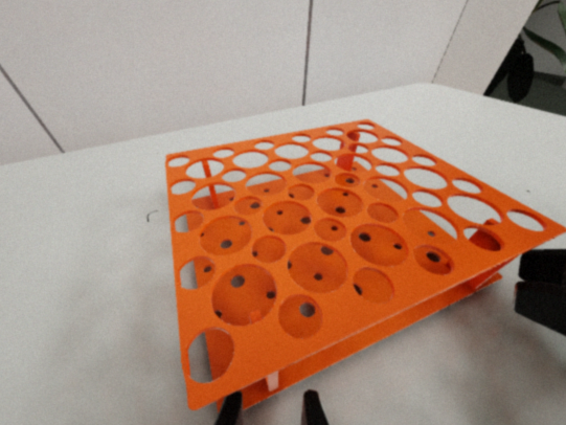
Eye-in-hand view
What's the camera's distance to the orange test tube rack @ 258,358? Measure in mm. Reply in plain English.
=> The z-distance from the camera to the orange test tube rack @ 258,358 is 76 millimeters.
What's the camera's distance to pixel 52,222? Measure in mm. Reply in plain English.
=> The z-distance from the camera to pixel 52,222 is 202 millimeters.
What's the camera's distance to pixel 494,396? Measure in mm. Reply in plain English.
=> The z-distance from the camera to pixel 494,396 is 115 millimeters.
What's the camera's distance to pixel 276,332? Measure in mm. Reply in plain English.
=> The z-distance from the camera to pixel 276,332 is 83 millimeters.
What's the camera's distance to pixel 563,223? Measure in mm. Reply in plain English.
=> The z-distance from the camera to pixel 563,223 is 212 millimeters.
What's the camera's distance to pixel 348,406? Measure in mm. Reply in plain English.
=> The z-distance from the camera to pixel 348,406 is 110 millimeters.
